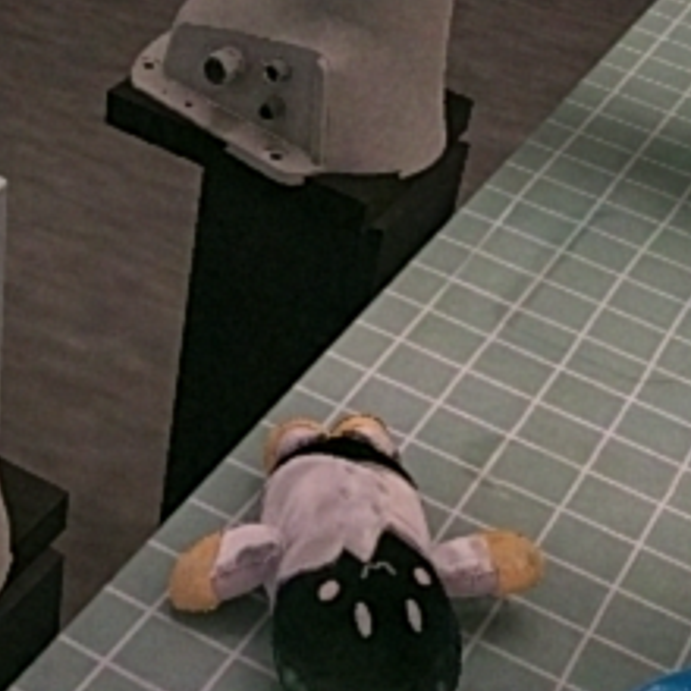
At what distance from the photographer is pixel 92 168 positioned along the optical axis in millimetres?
2370

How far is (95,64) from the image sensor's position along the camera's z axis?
2.590m

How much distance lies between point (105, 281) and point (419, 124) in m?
1.128

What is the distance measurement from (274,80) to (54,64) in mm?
1570

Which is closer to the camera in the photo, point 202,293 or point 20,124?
point 202,293

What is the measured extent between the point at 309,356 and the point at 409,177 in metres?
0.151

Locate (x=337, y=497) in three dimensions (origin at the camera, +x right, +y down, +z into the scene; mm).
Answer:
(-4, 73, 804)

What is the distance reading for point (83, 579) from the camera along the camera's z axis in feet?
5.827

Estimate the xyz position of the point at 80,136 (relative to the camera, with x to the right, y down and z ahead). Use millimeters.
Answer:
(-389, -306, 2427)

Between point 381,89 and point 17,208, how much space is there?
1.281m

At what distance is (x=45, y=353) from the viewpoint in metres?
2.047

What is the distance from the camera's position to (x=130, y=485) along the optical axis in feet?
6.218

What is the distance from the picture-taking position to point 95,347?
207.1 centimetres

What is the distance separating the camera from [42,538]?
83.1 cm

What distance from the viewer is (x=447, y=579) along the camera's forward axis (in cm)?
81.1

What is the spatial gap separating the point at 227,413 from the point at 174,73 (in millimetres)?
268

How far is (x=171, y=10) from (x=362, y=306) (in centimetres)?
172.5

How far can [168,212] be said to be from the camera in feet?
7.600

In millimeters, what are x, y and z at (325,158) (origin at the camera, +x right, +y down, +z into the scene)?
(-14, -123, 1092)
